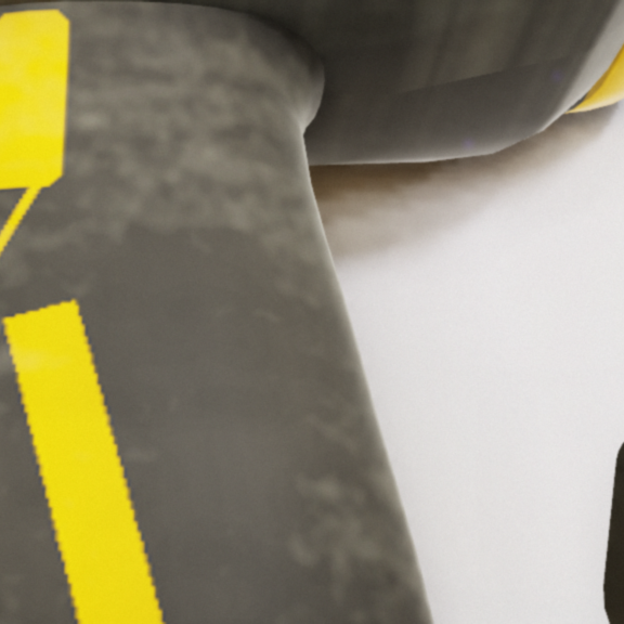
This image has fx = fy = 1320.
1. In the wrist camera's image, what's the vertical gap between the surface at x=397, y=177 and the gripper's pointing direction (cm)?
Up: 1.5 cm.
2. To aim at the surface at x=56, y=403, where should the TCP go, across and up or down (cm)?
Right: 0.1 cm; up: 0.8 cm.
3. tcp to the surface at x=397, y=177 along the approach axis, how far
Answer in cm.
7.3 cm.
4. Guess how far the surface at x=56, y=403 is from the lens. Answer in cm.
10.8 cm.
5. is the surface at x=397, y=177 left of the jaws
Nope.
